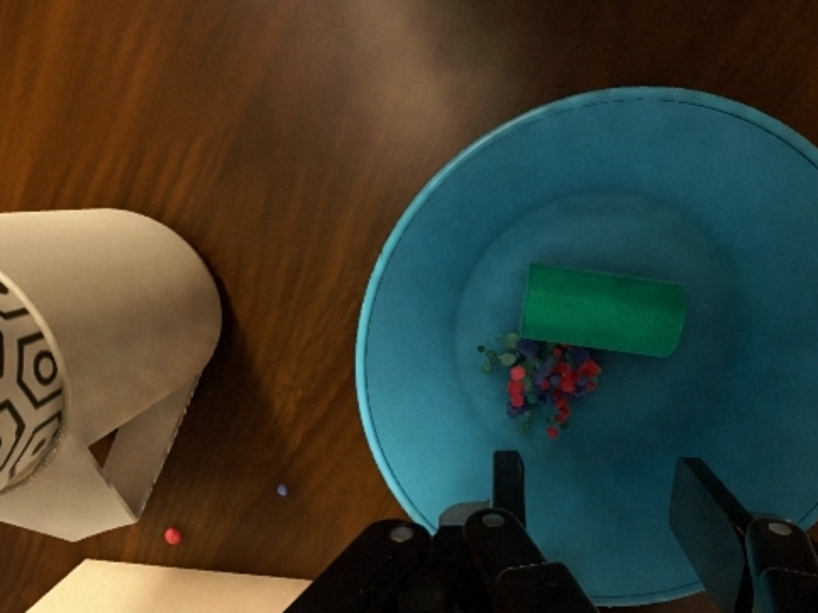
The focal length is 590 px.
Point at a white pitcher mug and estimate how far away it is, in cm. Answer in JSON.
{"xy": [124, 293], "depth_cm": 18.8}
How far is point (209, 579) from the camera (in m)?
0.292
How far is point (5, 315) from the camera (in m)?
0.147
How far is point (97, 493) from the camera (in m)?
0.185
